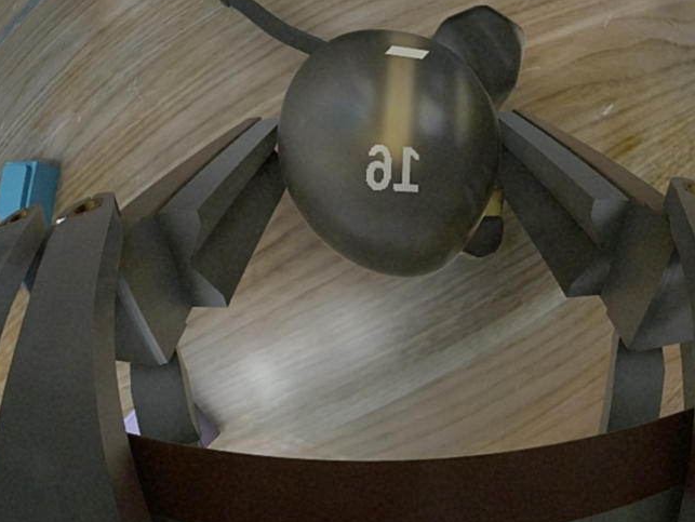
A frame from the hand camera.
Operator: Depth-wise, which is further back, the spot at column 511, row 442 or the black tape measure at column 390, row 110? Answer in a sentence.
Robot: Between the spot at column 511, row 442 and the black tape measure at column 390, row 110, the one lying at greater depth is the spot at column 511, row 442.
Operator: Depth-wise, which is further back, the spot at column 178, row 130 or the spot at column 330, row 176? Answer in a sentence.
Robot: Between the spot at column 178, row 130 and the spot at column 330, row 176, the one lying at greater depth is the spot at column 178, row 130.
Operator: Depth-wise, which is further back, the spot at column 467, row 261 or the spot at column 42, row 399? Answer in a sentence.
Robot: Between the spot at column 467, row 261 and the spot at column 42, row 399, the one lying at greater depth is the spot at column 467, row 261.
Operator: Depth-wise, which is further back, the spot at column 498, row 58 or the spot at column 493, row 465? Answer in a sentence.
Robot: Between the spot at column 498, row 58 and the spot at column 493, row 465, the one lying at greater depth is the spot at column 498, row 58.
